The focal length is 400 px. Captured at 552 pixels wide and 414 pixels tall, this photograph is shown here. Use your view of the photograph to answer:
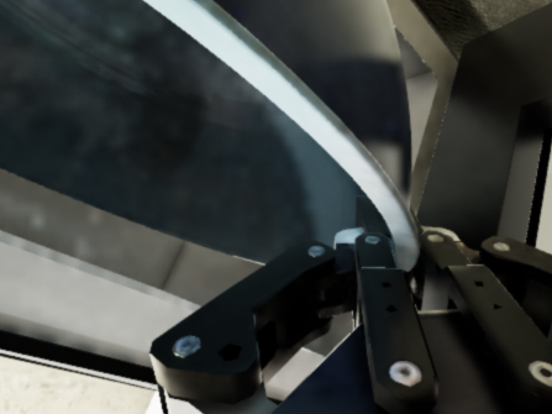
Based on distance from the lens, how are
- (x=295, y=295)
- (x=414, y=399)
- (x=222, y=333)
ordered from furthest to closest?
(x=295, y=295)
(x=222, y=333)
(x=414, y=399)

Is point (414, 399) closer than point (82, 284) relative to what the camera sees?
Yes

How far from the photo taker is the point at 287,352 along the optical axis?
0.115 meters

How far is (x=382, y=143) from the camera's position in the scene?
81 mm

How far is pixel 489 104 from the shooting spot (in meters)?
0.217

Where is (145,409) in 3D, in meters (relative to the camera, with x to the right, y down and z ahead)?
(-0.149, 0.236, 0.493)

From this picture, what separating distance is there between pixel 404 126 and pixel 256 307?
5.9 centimetres

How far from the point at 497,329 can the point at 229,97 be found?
0.240 m

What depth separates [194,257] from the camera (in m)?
0.435

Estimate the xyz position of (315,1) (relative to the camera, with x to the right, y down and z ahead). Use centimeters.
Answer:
(0.7, -3.5, 6.5)

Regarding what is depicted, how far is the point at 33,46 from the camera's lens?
26.3cm

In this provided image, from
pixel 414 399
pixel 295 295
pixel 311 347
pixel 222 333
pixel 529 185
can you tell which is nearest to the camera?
pixel 414 399

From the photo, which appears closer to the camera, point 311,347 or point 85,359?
point 85,359

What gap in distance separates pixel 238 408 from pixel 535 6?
298 millimetres

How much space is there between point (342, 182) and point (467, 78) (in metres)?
0.114

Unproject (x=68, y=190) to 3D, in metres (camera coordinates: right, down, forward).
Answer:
(-0.145, -0.012, 0.298)

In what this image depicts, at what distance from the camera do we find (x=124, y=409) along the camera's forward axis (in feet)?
1.577

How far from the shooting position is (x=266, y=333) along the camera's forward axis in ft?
0.364

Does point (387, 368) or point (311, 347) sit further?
point (311, 347)

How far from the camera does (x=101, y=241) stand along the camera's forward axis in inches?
16.79

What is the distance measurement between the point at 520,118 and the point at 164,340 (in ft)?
0.659

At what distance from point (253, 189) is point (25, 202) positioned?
0.782 ft

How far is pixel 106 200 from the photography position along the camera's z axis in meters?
0.305
